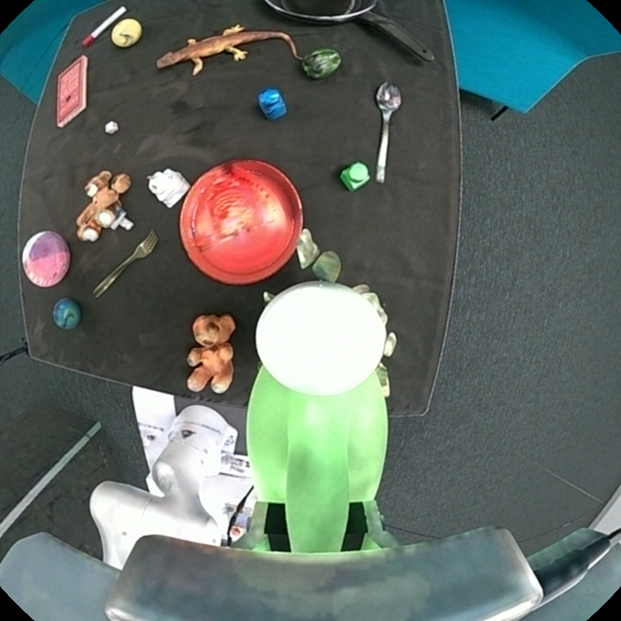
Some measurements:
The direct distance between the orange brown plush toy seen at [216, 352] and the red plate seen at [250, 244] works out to 18.4 cm.
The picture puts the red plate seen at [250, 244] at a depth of 44.6 cm.
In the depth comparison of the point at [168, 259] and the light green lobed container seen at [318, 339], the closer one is the light green lobed container seen at [318, 339].
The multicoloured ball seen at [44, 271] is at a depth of 36.7 cm.
